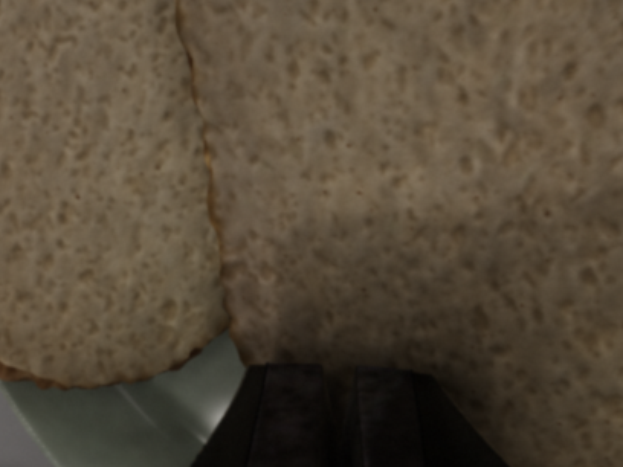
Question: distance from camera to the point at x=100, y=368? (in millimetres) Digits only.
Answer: 132

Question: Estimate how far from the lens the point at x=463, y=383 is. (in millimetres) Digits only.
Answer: 109

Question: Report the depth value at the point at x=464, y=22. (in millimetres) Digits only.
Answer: 88

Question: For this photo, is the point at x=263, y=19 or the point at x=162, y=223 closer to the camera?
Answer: point at x=263, y=19

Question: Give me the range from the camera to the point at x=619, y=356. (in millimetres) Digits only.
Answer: 97

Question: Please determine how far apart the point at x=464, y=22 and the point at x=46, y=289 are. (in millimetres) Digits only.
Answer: 88

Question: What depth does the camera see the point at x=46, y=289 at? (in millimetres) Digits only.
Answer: 127

